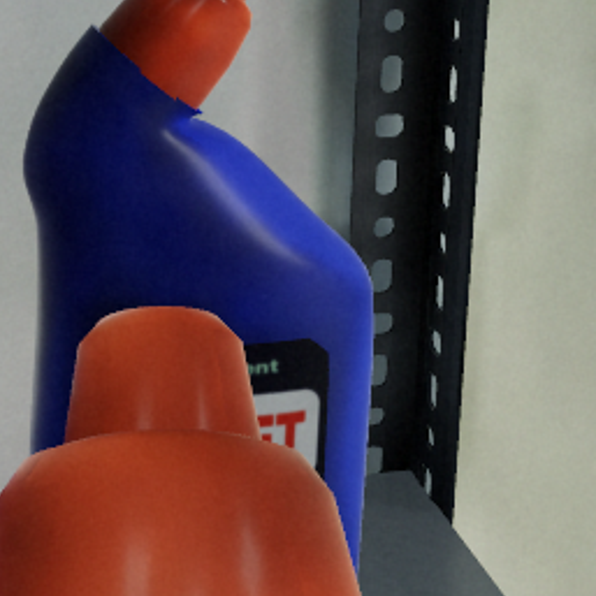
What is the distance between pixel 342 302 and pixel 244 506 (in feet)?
0.838

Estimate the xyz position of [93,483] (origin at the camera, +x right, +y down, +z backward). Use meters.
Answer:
(-0.015, 0.013, -0.097)

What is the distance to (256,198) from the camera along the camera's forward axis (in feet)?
1.116

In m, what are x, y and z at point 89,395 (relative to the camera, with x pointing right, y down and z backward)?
(-0.016, 0.008, -0.107)

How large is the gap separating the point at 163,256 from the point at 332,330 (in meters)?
0.050

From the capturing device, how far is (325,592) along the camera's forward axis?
0.099 metres

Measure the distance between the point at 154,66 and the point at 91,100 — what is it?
1.7cm

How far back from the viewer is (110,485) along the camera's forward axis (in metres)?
0.097

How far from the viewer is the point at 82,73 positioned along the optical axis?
32.2 cm

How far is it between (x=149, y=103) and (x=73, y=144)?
21 mm

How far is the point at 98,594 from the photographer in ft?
0.307

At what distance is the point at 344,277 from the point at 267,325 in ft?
0.081

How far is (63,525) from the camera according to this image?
9.7 centimetres

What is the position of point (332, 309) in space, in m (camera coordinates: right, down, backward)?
(0.009, 0.003, -0.351)

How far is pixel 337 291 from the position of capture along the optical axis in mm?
351

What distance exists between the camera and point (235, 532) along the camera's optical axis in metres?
0.097

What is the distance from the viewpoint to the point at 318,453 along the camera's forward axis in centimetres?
36.5
